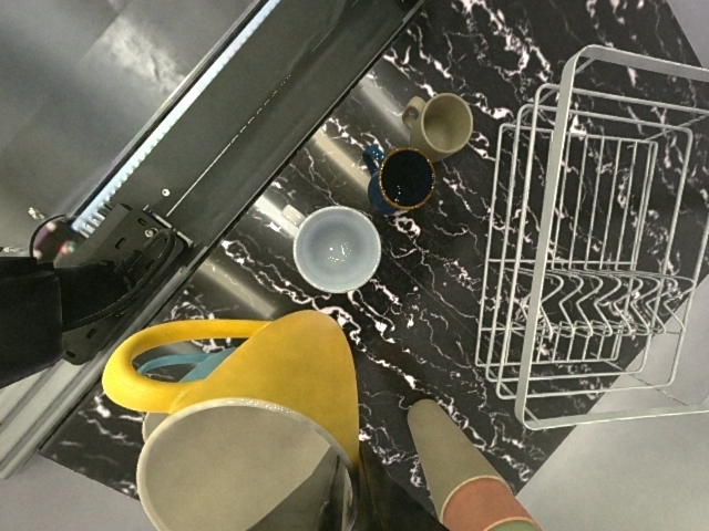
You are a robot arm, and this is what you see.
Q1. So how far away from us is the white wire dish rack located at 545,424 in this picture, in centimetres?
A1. 24.6 cm.

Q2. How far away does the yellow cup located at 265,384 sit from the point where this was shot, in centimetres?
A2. 7.4 cm.

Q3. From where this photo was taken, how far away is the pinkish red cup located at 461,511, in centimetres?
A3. 20.7 cm.

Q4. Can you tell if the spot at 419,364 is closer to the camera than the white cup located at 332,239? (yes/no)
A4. No.

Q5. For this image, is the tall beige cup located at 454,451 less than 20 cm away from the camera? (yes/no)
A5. No.

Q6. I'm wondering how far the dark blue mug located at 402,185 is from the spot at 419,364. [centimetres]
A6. 28.3 cm.

